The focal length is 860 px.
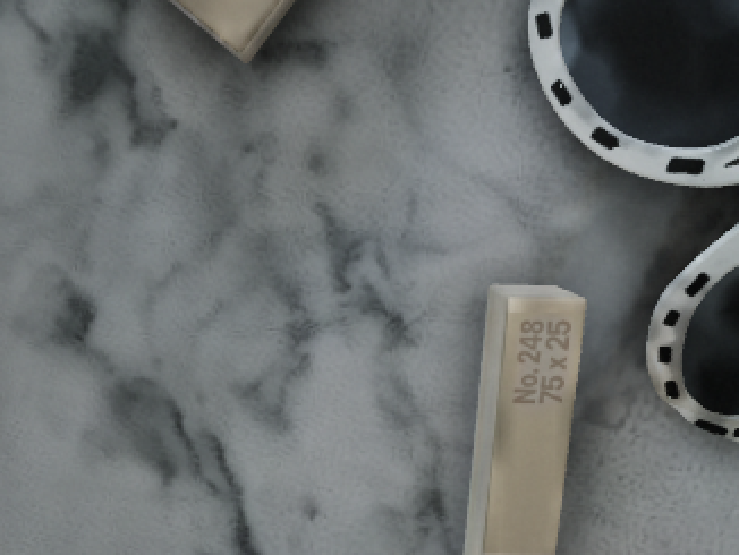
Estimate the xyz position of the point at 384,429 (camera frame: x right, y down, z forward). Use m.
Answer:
(0.003, 0.034, 0.190)

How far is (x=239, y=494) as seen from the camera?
19.0cm

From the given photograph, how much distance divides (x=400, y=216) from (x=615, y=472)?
0.249 ft

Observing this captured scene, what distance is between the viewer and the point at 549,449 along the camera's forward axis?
0.543ft

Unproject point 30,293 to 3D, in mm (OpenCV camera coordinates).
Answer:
(-72, 4, 184)

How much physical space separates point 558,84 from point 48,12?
0.329ft

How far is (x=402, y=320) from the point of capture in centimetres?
18.8

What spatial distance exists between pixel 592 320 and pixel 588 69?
5.1 cm

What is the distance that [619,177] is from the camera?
0.19m

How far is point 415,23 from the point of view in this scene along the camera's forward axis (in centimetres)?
18.2

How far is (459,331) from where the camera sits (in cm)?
18.8

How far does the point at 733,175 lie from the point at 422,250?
6.1cm

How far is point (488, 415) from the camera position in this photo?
174 mm

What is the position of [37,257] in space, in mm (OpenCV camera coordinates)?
(-70, -4, 183)

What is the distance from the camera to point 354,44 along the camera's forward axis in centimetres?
18.1

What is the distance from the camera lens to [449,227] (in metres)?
0.19

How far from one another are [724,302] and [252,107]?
0.10 m

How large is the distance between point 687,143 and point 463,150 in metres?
0.04
